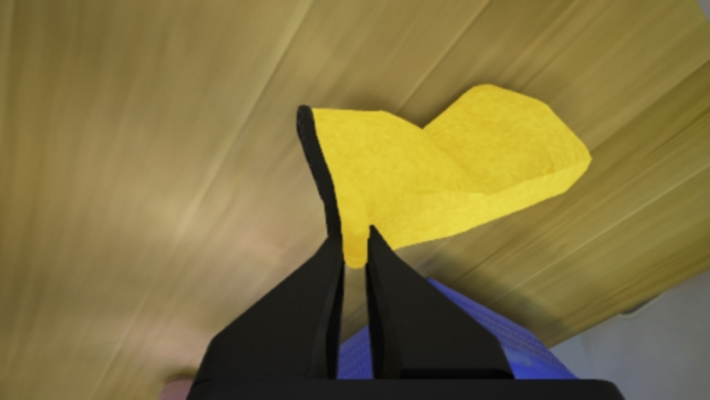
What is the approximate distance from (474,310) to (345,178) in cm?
23.5

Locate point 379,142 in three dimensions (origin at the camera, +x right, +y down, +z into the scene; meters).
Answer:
(0.011, -0.026, 0.134)

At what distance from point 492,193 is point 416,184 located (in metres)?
0.045

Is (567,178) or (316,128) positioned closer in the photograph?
(316,128)

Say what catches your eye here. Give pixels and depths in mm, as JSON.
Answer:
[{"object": "yellow cloth", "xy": [370, 177], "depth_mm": 122}]

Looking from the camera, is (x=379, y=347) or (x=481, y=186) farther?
(x=481, y=186)

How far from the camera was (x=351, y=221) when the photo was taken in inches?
4.10

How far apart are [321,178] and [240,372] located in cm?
7.6

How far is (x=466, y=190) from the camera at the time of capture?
140 mm

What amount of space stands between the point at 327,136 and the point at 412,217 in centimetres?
5.2

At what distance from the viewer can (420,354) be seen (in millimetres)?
51

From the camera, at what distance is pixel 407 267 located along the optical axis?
3.24 inches

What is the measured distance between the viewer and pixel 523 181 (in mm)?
148

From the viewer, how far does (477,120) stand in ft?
0.564

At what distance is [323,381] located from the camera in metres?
0.047

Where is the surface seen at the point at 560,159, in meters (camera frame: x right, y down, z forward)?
(0.109, -0.022, 0.157)

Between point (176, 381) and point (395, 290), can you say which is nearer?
point (395, 290)

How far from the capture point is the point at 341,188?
0.367ft
